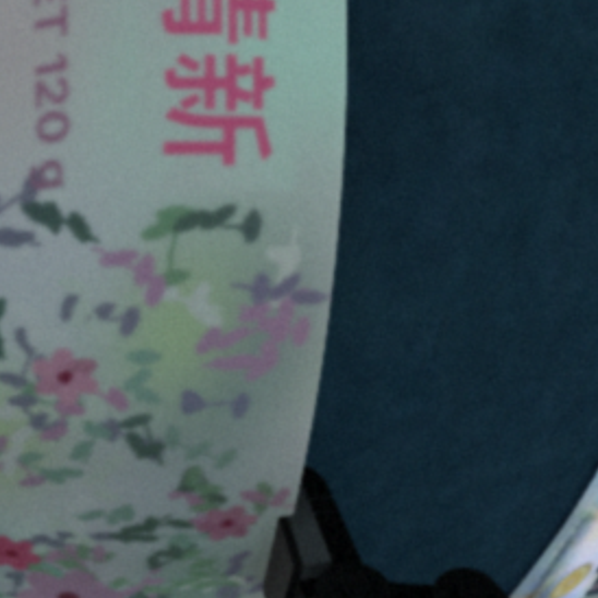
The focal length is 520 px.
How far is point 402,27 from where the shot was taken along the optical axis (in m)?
0.153

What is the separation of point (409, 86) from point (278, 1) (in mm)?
114

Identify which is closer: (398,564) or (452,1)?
(452,1)

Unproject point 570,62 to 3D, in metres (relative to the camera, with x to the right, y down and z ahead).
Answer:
(0.115, -0.086, 0.176)

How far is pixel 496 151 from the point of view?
0.178 metres

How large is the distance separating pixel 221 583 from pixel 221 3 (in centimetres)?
10.2

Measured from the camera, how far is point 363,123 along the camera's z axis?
0.526 ft

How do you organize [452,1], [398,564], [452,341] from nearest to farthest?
[452,1], [452,341], [398,564]

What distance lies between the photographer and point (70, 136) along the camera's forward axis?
5.7 centimetres

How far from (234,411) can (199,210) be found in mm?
32

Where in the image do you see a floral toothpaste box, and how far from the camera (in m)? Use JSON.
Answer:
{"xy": [79, 153], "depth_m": 0.058}

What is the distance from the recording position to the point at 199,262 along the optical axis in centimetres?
6.8

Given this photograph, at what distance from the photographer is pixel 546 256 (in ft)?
0.656

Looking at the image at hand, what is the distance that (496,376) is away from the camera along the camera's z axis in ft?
0.699

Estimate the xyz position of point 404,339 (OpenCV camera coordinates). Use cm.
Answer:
(4.0, 1.5, 19.2)

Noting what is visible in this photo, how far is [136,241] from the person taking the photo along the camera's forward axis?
6.5 centimetres

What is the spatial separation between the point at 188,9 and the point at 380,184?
120mm

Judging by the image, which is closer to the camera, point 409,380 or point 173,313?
point 173,313
